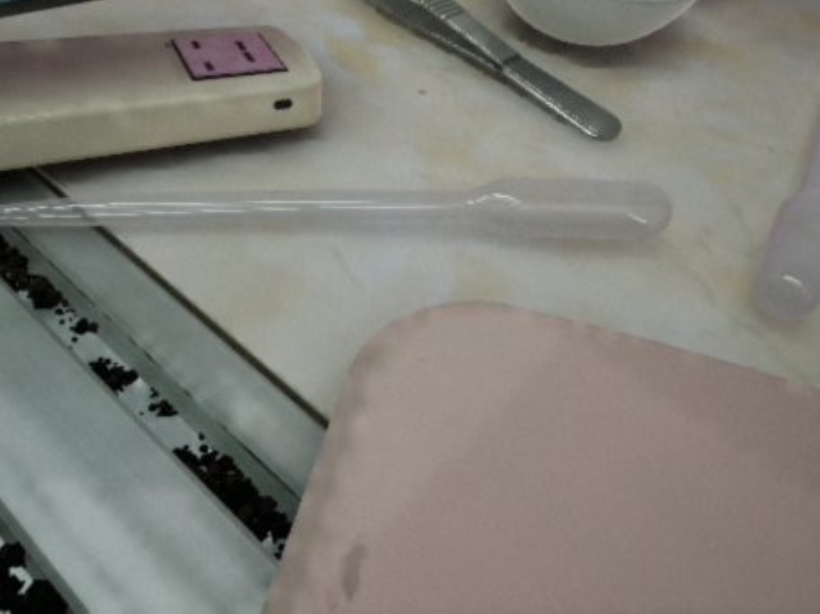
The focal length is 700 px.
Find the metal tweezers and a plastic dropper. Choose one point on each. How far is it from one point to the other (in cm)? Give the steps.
Metal tweezers: at (462, 29), depth: about 19.1 cm
Plastic dropper: at (490, 200), depth: about 13.5 cm
Difference across the image: about 5.2 cm
Depth difference = 19.1 - 13.5 = 5.6 cm
Total distance = sqrt(difference across the image^2 + depth difference^2) = sqrt(5.2^2 + 5.6^2) = 7.6 cm
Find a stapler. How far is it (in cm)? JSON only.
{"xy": [259, 81], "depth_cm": 14.8}
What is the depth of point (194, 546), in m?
0.093
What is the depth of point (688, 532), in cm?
6.7
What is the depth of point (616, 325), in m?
0.130
